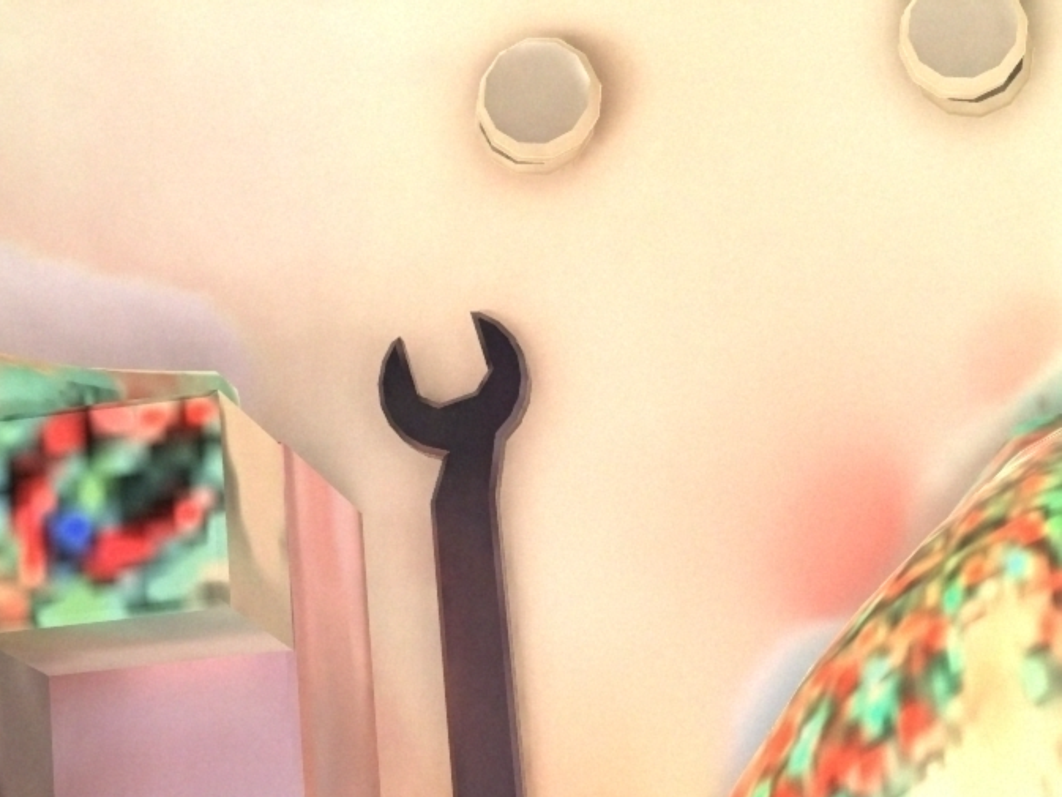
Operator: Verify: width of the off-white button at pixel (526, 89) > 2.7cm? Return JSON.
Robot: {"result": false}
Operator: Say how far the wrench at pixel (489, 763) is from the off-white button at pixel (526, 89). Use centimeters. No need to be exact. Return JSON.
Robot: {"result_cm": 9}
